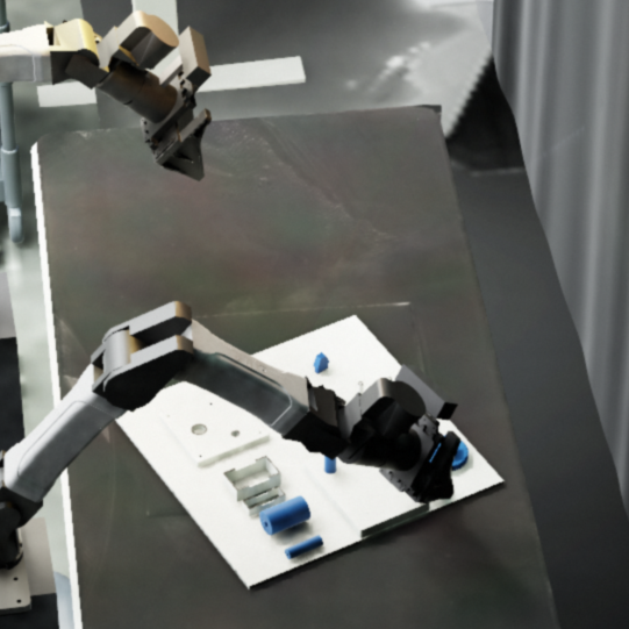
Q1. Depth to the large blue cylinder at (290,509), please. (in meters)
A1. In this image, the depth of the large blue cylinder at (290,509) is roughly 4.45 m.

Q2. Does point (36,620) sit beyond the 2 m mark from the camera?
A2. Yep

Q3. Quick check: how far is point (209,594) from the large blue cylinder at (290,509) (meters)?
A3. The real-world distance between point (209,594) and the large blue cylinder at (290,509) is approximately 0.16 m.

